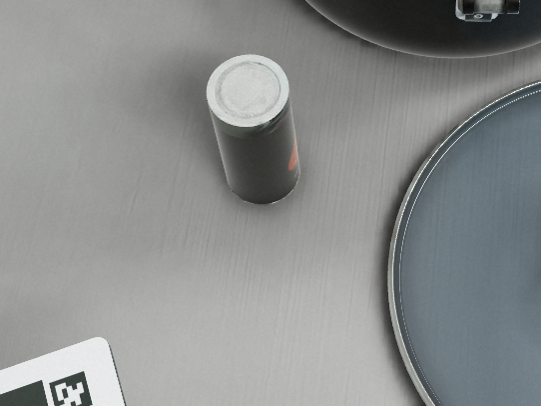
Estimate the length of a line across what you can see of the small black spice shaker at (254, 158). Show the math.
Real size ≈ 3.9 cm
Edges: (223, 165), (297, 150)
Size in pixels = √((297 - 223)² + (165 - 150)²) = 76 px
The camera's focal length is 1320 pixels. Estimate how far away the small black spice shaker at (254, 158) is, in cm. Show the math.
Depth = focal length · real size / size in pixels = 1320 · 3.9 / 76 = 67.7 cm
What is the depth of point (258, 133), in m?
0.638
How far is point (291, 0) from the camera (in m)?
0.775
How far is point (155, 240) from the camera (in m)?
0.703
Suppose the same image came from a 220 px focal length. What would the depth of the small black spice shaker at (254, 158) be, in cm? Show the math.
Depth = focal length · real size / size in pixels = 220 · 3.9 / 76 = 11.3 cm
